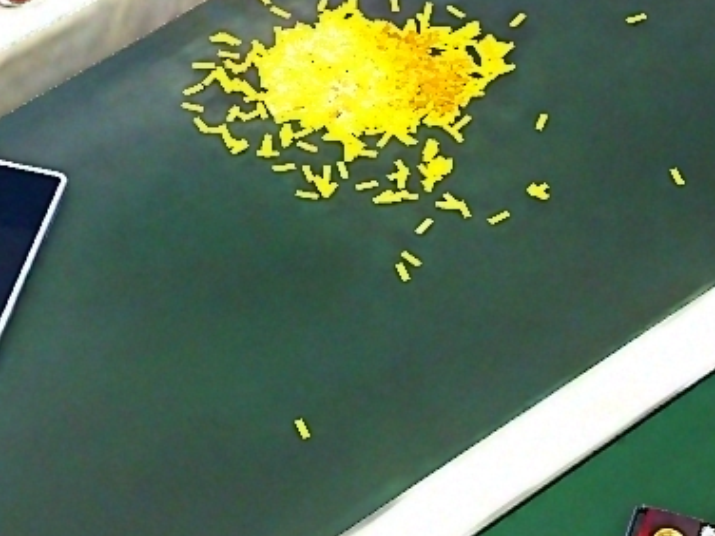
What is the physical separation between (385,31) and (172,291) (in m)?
0.27

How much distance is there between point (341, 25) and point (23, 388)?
378 mm

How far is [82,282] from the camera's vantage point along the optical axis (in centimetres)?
218.9

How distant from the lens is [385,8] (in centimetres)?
236.5

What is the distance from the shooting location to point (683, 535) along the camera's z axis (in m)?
2.05

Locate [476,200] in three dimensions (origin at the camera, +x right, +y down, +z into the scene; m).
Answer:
(0.077, -0.044, 2.246)

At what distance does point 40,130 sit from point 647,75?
16.01 inches

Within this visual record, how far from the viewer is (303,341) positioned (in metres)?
2.16

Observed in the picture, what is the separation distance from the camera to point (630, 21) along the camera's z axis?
7.743 feet

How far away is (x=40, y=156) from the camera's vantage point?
2262 millimetres

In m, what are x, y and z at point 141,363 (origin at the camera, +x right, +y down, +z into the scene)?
(-0.133, 0.059, 2.145)

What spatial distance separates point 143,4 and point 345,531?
1.471 feet

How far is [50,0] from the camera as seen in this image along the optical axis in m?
2.29

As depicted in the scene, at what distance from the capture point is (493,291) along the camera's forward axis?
2193mm

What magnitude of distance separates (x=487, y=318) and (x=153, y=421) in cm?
22.4

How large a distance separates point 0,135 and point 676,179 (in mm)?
441

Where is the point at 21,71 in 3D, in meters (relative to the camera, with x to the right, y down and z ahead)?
(-0.220, -0.129, 2.284)

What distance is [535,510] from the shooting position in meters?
2.08
